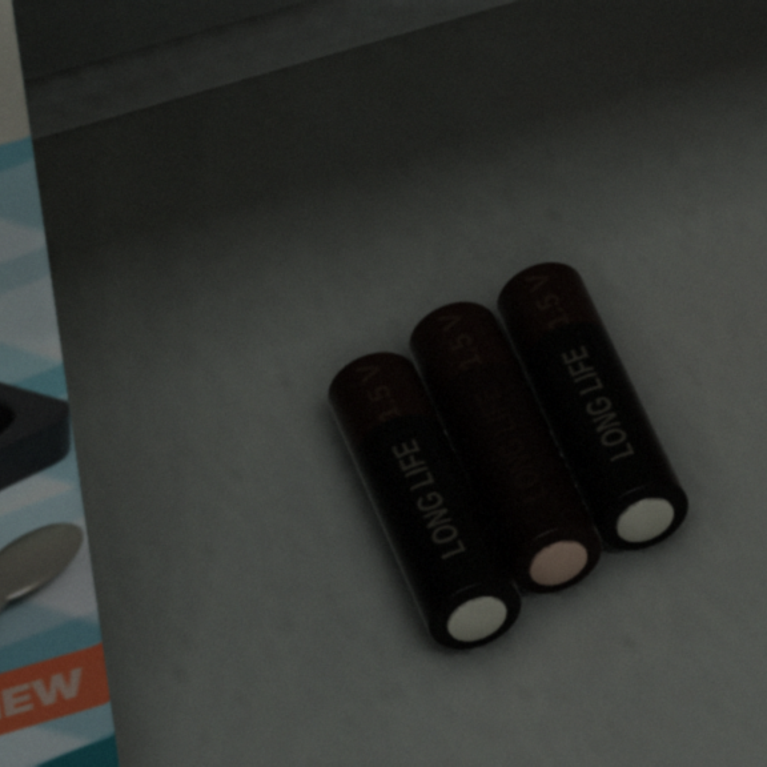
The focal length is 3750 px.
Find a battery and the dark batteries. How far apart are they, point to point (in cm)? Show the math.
Battery: pixel (472, 577), depth ≈ 52.7 cm
Dark batteries: pixel (601, 401), depth ≈ 55.0 cm
Offset across the image ≈ 3.1 cm
Depth offset = 55.0 - 52.7 = 2.3 cm
Distance = sqrt(offset across the image^2 + depth offset^2) = sqrt(3.1^2 + 2.3^2) = 3.9 cm
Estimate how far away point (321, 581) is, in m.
0.546
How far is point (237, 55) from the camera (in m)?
0.625
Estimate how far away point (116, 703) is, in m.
0.532
